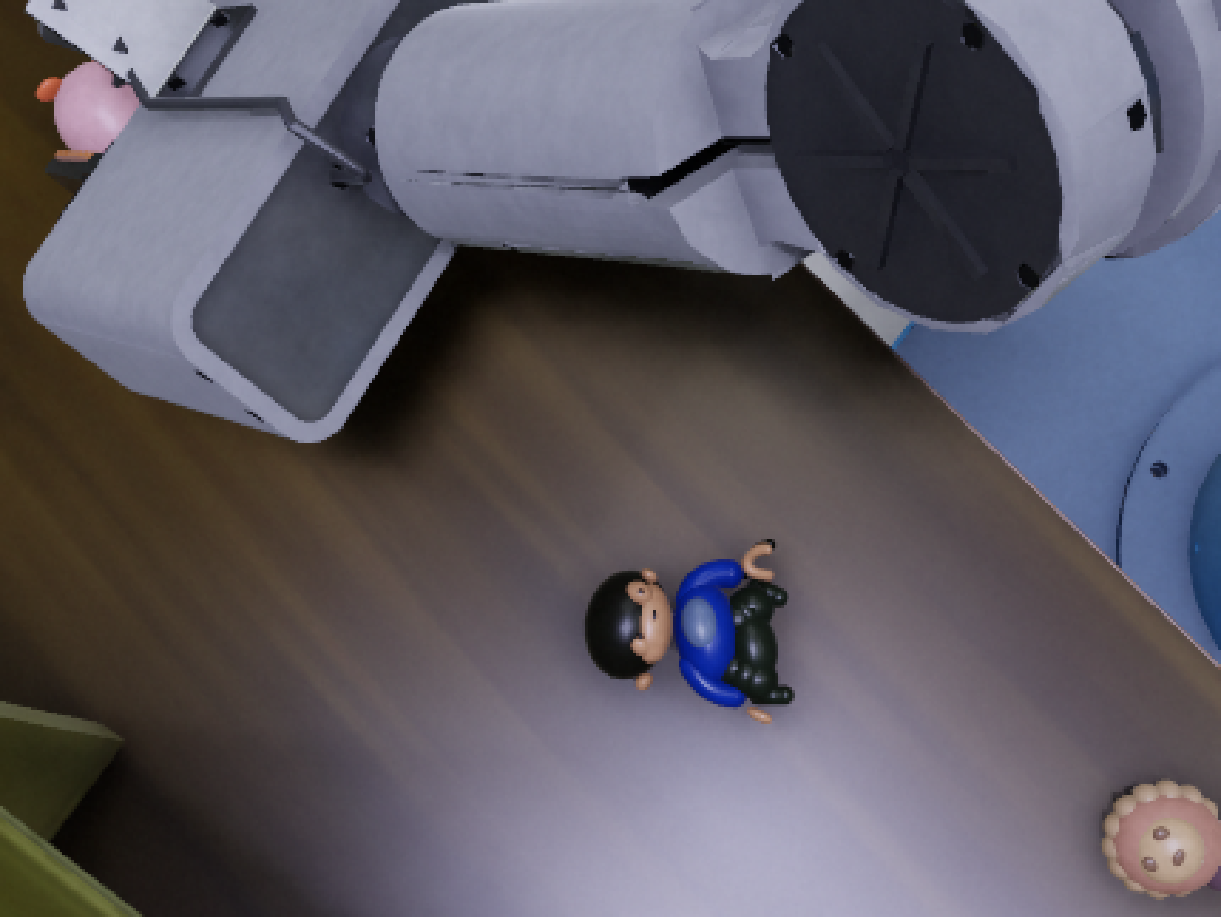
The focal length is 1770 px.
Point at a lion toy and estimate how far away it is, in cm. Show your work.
Location: (1157, 819)
Opposite edges: (1161, 781), (1161, 899)
Span in the image = 899 − 781 = 118 px
True span ≈ 3.0 cm
Depth = focal length × true span ÷ span in the image = 1770 × 3.0 ÷ 118 = 45.0 cm
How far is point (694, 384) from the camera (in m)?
0.486
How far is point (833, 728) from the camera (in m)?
0.464
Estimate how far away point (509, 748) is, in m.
0.474
